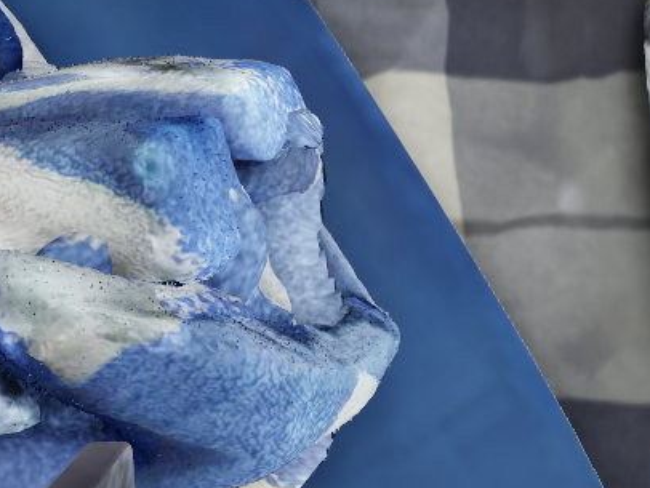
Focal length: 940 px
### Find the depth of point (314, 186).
35.4cm

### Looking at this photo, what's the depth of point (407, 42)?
47.3cm

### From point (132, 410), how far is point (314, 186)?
11.1cm

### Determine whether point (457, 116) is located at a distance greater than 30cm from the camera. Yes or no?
yes

